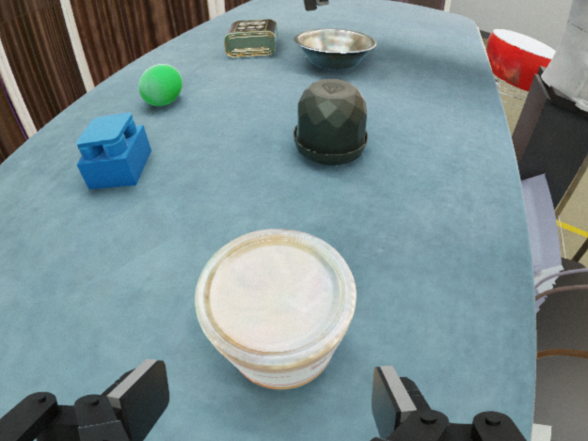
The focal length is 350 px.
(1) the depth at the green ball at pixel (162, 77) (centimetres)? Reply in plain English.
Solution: Seen from the camera, the green ball at pixel (162, 77) lies at a depth of 43 centimetres.
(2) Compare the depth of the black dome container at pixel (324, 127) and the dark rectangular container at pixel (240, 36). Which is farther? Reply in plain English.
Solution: Ranking the black dome container at pixel (324, 127) and the dark rectangular container at pixel (240, 36) by depth, the farther comes out as the dark rectangular container.
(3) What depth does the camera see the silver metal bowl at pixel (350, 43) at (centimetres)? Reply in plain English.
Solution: The silver metal bowl at pixel (350, 43) appears at a camera distance of 57 centimetres.
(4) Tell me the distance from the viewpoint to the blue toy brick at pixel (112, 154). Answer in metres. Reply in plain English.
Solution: The blue toy brick at pixel (112, 154) has a depth from the camera of 0.32 metres.
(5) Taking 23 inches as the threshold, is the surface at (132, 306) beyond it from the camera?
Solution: no
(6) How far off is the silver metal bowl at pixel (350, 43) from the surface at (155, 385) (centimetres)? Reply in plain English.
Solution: The segment joining the surface at (155, 385) and the silver metal bowl at pixel (350, 43) has a length of 61 centimetres.
